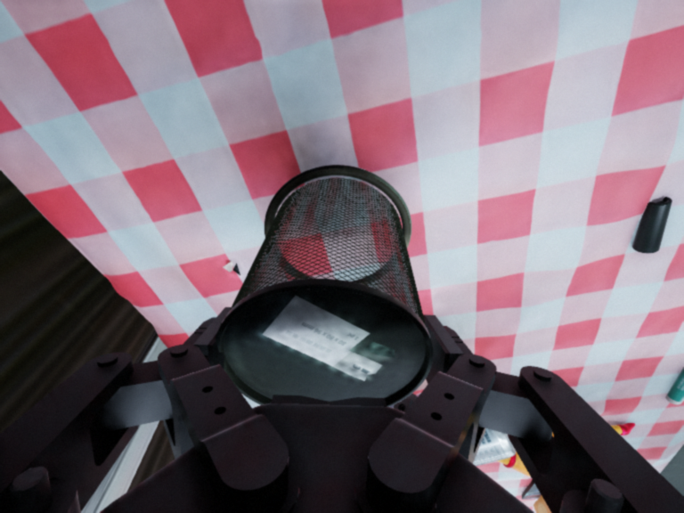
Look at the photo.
The black marker cap near column 660, row 214 is farther from the camera than the black mesh pen holder near column 318, row 292 by 12.5 cm.
Comparing point column 297, row 488 with point column 373, row 92, the object at greater depth is point column 373, row 92.
Given point column 478, row 77 and point column 549, row 270, the farther one from the lens is point column 549, row 270.
Of point column 75, row 434 and point column 131, row 115, the one in front from the camera's view is point column 75, row 434.
The distance from the black marker cap near column 660, row 214 to the black mesh pen holder near column 318, row 292 is 27.5 cm.
distance from point column 75, row 434 to point column 68, row 500 is roughly 1.5 cm
The estimated depth of point column 68, row 500 from the camera is 6.0 cm.
A straight line from point column 131, row 115 to point column 297, row 488 would be 22.7 cm long.
